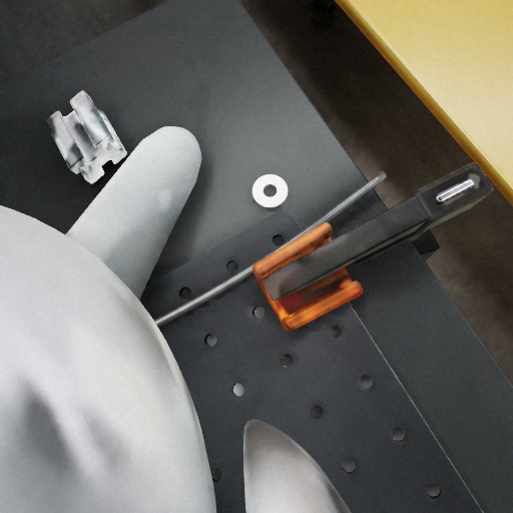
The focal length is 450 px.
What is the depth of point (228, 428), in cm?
19.8
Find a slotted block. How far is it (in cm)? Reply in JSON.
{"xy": [89, 133], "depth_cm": 21.9}
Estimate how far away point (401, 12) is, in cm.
23.4
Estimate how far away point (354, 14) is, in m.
0.238
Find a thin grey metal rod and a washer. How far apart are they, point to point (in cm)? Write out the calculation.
Thin grey metal rod: at (369, 186), depth ≈ 21.9 cm
Washer: at (265, 179), depth ≈ 23.5 cm
Offset across the image ≈ 5.0 cm
Depth offset = 23.5 - 21.9 = 1.6 cm
Straight-line distance = √(offset across the image² + depth offset²) = √(5.0² + 1.6²) = 5.2 cm
